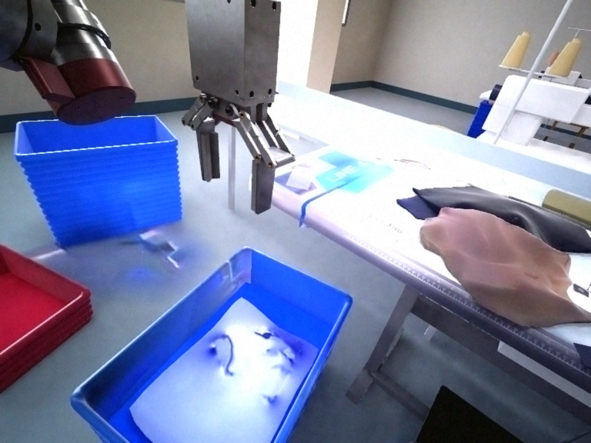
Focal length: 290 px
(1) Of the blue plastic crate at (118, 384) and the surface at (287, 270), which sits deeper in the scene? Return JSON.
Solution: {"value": "surface at (287, 270)"}
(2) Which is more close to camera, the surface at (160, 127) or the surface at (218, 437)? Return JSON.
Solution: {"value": "surface at (218, 437)"}
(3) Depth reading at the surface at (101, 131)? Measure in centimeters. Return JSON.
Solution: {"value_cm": 165.5}
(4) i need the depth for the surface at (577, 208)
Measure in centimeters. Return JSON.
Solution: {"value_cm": 96.0}
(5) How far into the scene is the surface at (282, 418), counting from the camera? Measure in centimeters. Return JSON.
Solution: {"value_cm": 76.5}
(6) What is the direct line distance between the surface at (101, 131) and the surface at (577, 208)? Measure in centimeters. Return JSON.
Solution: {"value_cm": 218.9}
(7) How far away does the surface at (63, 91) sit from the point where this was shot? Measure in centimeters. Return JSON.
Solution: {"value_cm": 24.3}
